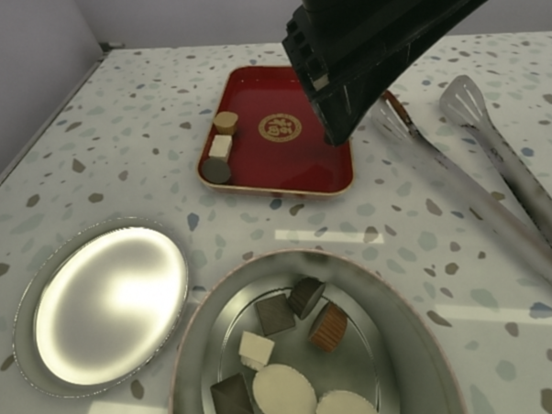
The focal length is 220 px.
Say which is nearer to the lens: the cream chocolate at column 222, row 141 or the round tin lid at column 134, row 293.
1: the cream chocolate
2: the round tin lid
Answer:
2
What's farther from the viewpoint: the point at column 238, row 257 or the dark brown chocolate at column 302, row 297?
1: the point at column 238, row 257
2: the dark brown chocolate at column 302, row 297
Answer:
1
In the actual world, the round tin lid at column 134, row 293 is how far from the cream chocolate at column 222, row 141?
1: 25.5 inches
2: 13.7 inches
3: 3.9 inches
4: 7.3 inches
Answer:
4
